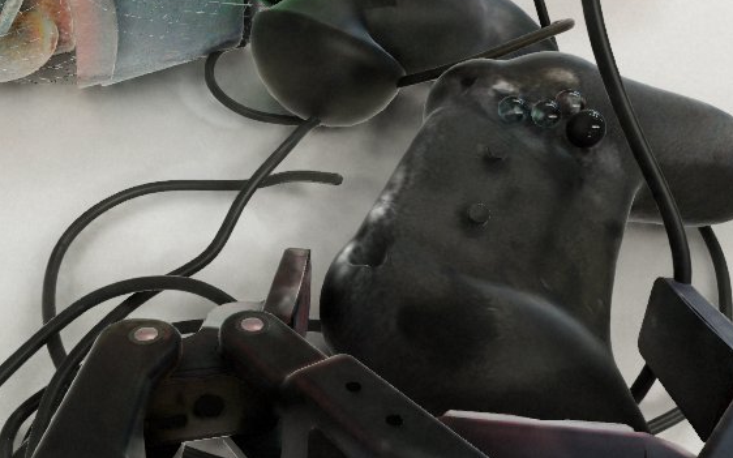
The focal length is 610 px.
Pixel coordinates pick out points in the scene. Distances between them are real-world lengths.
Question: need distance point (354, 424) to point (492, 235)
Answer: Around 8.6 cm.

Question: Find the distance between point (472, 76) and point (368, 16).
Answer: My estimate is 4.6 cm.

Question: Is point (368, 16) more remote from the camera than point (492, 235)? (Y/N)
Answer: Y

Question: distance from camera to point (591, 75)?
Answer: Estimated at 18.9 cm.

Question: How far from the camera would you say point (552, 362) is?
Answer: I'd say 13.0 cm.

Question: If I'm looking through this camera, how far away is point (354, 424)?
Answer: Close to 8.4 cm.

